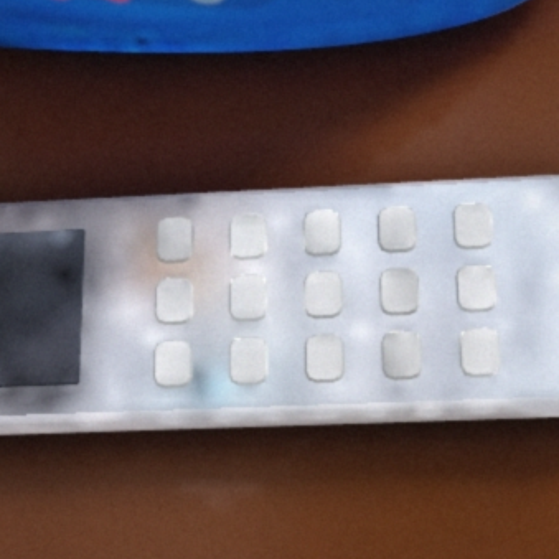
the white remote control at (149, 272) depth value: 28.5 centimetres
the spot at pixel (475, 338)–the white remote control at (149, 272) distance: 6.0 centimetres
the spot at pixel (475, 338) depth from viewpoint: 27.4 centimetres
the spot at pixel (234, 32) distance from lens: 30.7 centimetres
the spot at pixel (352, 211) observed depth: 28.6 centimetres
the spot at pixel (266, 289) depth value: 28.1 centimetres
